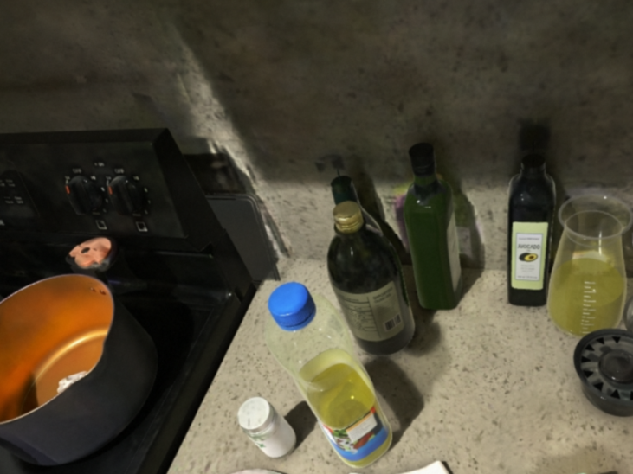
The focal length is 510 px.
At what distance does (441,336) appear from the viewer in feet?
2.374

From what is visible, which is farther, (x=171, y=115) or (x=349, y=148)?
(x=171, y=115)

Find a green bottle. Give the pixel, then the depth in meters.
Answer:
[436,249], 0.662 meters

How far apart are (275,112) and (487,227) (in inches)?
13.40

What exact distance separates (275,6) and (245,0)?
37 millimetres

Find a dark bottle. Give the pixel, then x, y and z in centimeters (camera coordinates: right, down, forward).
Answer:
[532,197], at (25.3, -4.6, 58.2)

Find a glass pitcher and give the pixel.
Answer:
(592, 246)

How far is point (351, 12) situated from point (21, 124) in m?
0.620

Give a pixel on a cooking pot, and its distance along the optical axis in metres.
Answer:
[31, 355], 0.796 metres

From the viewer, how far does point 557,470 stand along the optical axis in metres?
0.560

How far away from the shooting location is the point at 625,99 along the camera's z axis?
52.8cm

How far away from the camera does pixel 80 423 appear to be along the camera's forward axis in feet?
2.084

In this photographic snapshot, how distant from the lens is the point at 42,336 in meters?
0.801

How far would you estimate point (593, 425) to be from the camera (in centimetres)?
58.1

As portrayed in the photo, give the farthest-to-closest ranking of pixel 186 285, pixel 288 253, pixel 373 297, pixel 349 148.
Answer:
pixel 288 253 > pixel 186 285 > pixel 349 148 > pixel 373 297

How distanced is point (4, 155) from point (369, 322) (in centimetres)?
56.9

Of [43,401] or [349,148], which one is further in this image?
[43,401]

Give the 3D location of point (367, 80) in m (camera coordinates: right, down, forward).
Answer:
(0.063, -0.189, 0.614)

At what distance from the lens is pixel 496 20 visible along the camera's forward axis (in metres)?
0.514

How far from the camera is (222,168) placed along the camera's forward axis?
2.646 feet

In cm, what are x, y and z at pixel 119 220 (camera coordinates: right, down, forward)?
(-27.7, -2.3, 74.5)
